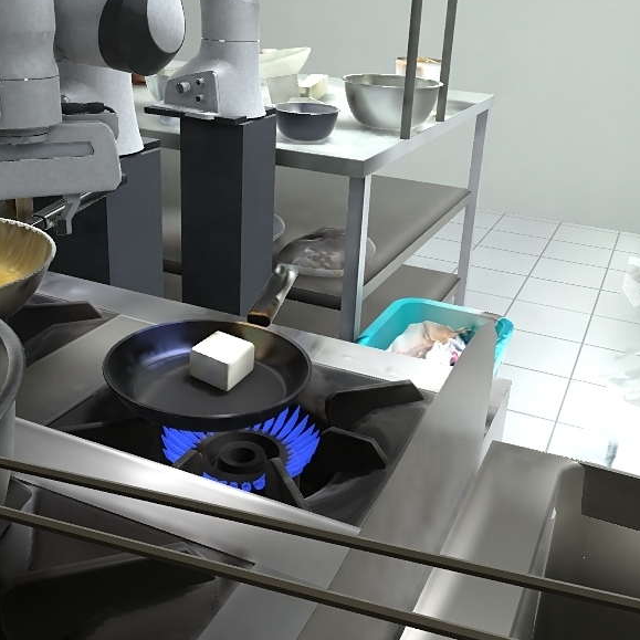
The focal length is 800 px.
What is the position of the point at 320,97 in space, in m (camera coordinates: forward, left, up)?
(2.385, 0.000, 0.665)

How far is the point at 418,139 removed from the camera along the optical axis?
1949 millimetres

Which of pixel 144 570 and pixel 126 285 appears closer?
pixel 144 570

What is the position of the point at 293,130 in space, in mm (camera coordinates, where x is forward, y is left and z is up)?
(1740, 58, 412)

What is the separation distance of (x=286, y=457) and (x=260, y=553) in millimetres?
326

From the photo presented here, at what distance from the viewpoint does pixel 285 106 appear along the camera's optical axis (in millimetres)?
1828

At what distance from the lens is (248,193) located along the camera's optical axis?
1.573 m

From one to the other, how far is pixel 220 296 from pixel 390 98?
638 millimetres

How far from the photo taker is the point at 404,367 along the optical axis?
0.885 meters

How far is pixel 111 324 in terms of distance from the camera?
37.12 inches

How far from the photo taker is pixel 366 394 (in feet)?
2.607

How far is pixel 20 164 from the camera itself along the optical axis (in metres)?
0.797

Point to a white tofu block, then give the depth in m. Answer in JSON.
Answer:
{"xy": [211, 360], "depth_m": 0.768}

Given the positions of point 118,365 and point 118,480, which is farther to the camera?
point 118,365

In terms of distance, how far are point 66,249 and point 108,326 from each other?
35.1cm

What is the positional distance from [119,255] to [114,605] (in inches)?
34.61

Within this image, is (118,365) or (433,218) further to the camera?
(433,218)

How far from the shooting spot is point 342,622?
0.393 metres

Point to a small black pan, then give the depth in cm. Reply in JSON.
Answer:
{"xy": [180, 401], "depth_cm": 74.8}
